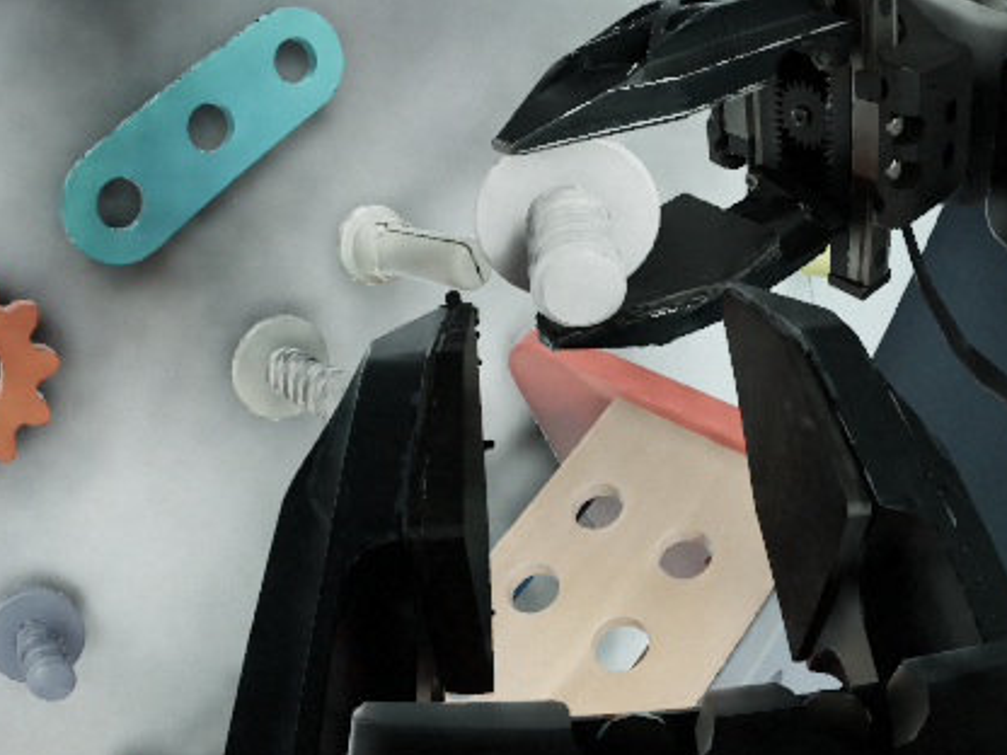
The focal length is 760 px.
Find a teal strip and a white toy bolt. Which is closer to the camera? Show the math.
Teal strip: at (168, 146), depth ≈ 20.0 cm
White toy bolt: at (584, 226), depth ≈ 11.9 cm
Depths: 11.9 < 20.0
Answer: white toy bolt
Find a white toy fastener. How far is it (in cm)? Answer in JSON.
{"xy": [390, 252], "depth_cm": 23.9}
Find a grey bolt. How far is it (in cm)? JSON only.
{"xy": [49, 635], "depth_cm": 18.9}
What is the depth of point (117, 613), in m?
0.23
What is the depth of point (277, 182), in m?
0.23
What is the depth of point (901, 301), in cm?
70.8
